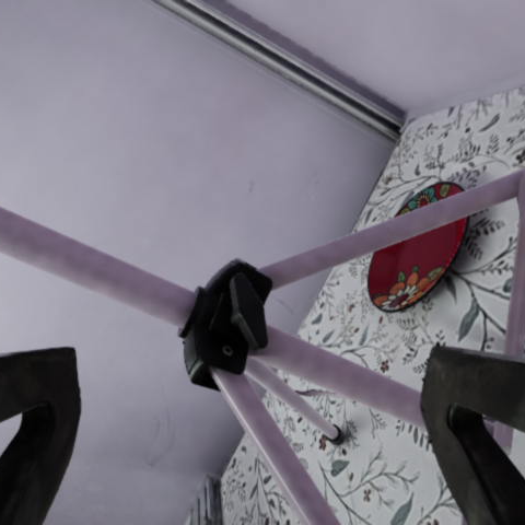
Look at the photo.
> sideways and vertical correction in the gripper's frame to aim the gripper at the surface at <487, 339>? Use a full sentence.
Move the gripper 7.6 in to the right and 3.9 in down.
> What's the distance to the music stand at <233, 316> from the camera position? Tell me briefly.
The music stand sits 7.3 in from the camera.
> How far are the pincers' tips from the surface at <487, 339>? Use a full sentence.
The surface at <487, 339> is located 12.5 in from the end effector's fingertips.
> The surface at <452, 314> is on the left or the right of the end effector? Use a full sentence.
With the gripper as reference, the surface at <452, 314> sits to the right.
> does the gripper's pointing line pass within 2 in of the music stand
Yes
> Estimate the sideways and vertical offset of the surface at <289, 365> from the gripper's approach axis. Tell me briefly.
It's 0.8 in to the right and 2.2 in down.
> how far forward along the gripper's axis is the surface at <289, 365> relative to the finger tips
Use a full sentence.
Along where the gripper points, the separation between its tips and the surface at <289, 365> is 4.2 in.
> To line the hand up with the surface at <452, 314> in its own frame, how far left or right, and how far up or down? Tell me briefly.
Move 7.5 in to the right and 3.9 in down.
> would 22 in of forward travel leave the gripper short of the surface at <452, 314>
No
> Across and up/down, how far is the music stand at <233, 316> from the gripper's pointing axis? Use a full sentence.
The gripper should go 0.3 in to the left and 0.8 in down.
